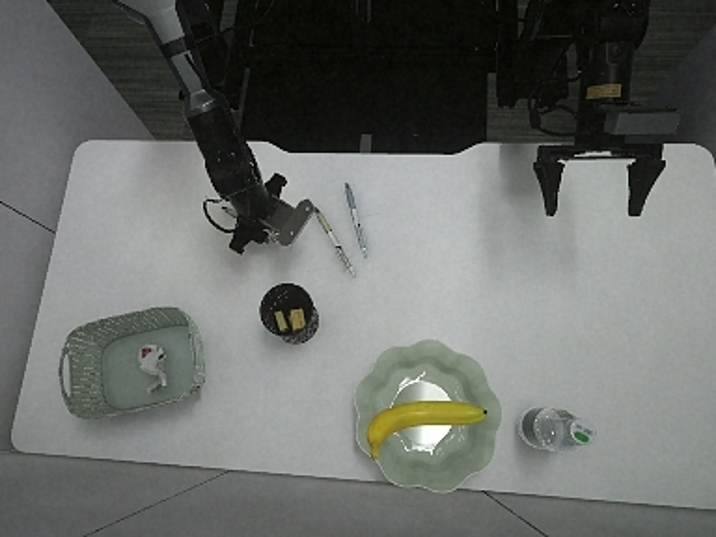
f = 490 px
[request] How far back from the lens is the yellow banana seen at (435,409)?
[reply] 75.2 cm.
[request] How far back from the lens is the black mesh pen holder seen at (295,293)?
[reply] 80.5 cm.
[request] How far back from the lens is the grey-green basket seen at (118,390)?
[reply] 80.3 cm.
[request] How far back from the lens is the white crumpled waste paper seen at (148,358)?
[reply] 80.2 cm.
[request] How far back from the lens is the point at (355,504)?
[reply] 58.5 cm.
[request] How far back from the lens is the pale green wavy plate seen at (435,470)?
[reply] 74.3 cm.
